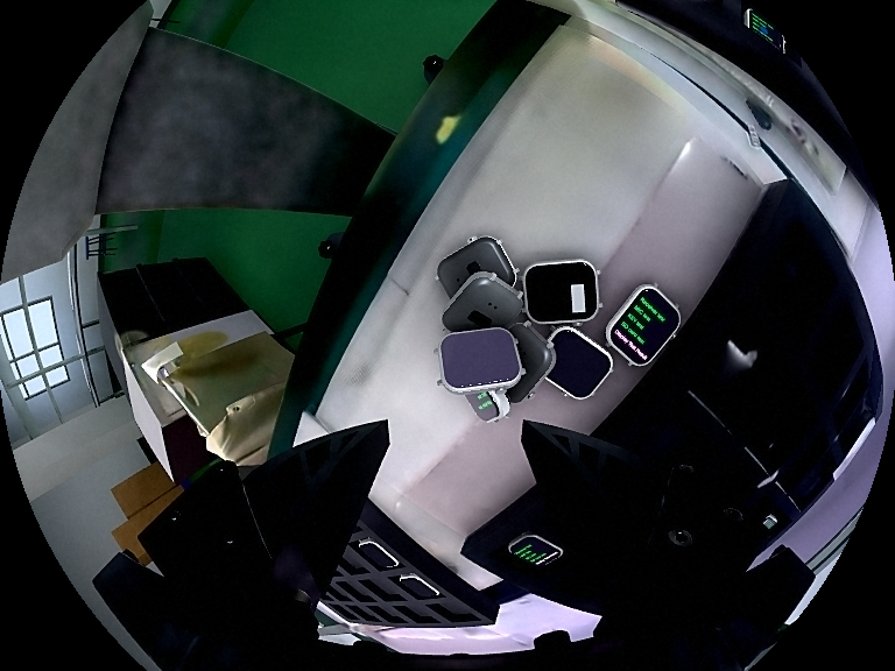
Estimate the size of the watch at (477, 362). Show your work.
Real size ≈ 4.4 cm
Endpoints: (439, 367), (519, 358)
Apparent size = sqrt((519 - 439)^2 + (367 - 358)^2) = 81 px
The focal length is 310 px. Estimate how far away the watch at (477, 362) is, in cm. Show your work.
Depth = focal length * real size / apparent size = 310 * 4.4 / 81 = 16.8 cm
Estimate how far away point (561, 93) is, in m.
0.145
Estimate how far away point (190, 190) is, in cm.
12.3
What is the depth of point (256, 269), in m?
1.280
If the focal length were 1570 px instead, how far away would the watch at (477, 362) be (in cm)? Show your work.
Depth = focal length * real size / apparent size = 1570 * 4.4 / 81 = 85.3 cm
